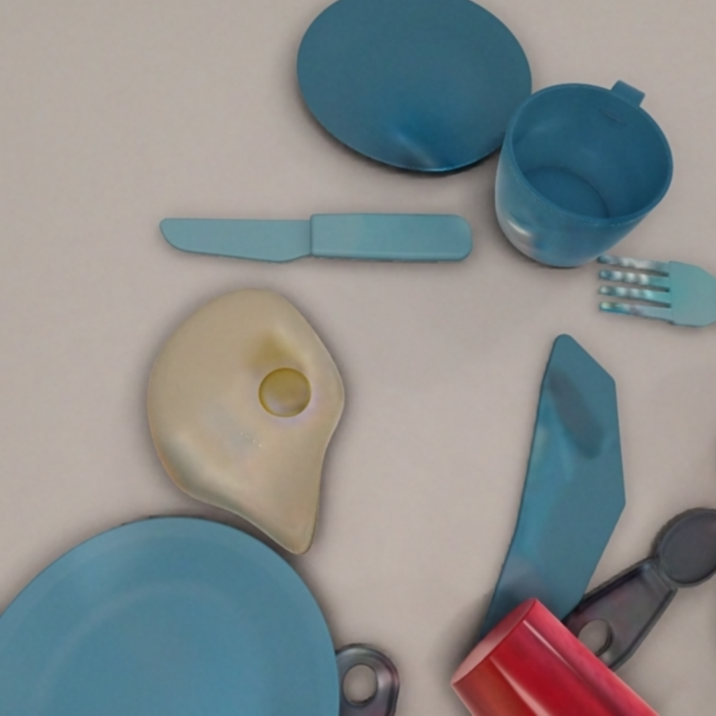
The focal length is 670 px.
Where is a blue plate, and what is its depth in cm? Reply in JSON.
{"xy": [393, 60], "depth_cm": 29.2}
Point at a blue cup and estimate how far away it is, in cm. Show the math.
Pixel: (619, 165)
Endpoints: (577, 83), (589, 261)
Size in the image = sqrt((589 - 577)**2 + (261 - 83)**2) = 178 px
Real size ~ 6.4 cm
Depth = focal length * real size / size in the image = 670 * 6.4 / 178 = 24.1 cm
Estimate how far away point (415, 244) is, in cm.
25.2
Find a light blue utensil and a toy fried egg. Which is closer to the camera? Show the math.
Light blue utensil: pixel (444, 234), depth ~ 25.5 cm
Toy fried egg: pixel (220, 397), depth ~ 21.3 cm
Comparison: 21.3 < 25.5
Closer: toy fried egg
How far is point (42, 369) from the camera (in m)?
0.224
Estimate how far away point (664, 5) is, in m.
0.329
